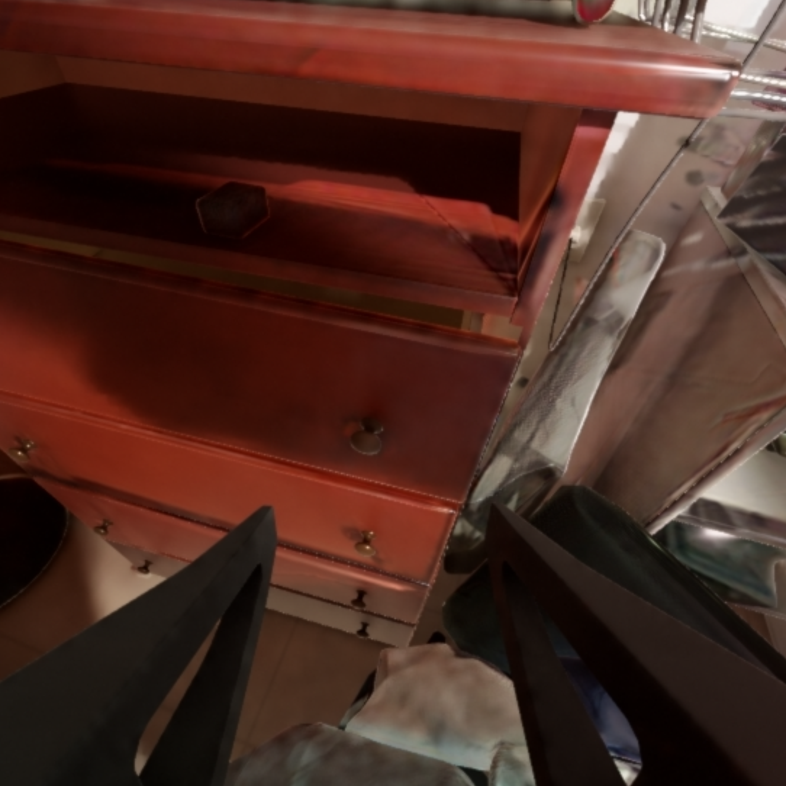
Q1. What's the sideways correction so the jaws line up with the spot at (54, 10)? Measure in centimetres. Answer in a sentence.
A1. In the left-right direction, the spot at (54, 10) is displaced from the claw by 14.2 cm left.

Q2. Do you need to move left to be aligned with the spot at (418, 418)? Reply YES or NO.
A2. NO

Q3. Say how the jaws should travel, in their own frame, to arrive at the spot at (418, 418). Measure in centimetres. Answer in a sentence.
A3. The TCP reaches the spot at (418, 418) after a tool-frame translation of 3.1 cm right, 8.3 cm down and 20.4 cm forward.

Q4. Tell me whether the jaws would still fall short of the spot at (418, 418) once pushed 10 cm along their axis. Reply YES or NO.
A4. YES

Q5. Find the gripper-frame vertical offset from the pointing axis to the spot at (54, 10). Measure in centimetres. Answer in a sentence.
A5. Aligning the fingers with the spot at (54, 10), as seen in the wrist camera, takes a vertical move of 15.4 cm up.

